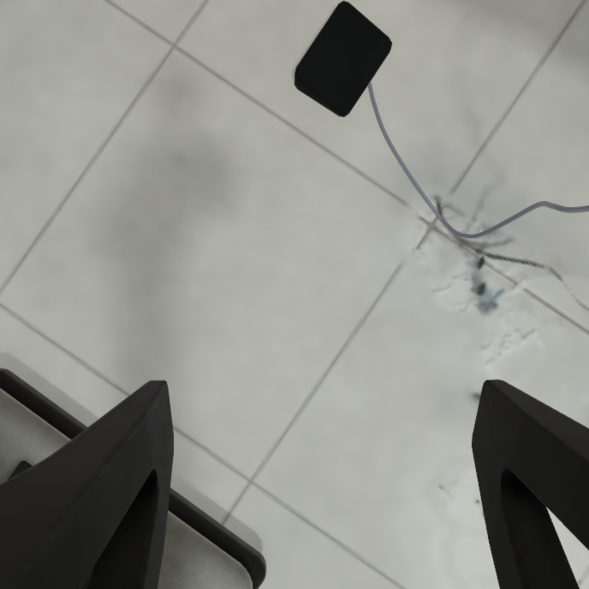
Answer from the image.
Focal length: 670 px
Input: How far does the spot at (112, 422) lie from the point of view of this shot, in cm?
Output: About 8.5 cm from the camera.
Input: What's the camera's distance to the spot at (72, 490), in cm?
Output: Estimated at 6.5 cm.
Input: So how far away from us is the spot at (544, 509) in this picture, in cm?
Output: 9.7 cm.
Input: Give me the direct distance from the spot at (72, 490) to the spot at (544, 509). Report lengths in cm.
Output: My estimate is 6.8 cm.
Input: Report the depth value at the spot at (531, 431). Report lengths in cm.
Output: The camera is 8.7 cm from the spot at (531, 431).
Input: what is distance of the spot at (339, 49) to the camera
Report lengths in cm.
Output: Estimated at 102.9 cm.
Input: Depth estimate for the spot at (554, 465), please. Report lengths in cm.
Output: Depth: 8.0 cm.
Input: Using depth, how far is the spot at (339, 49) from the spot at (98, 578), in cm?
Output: Close to 102.7 cm.
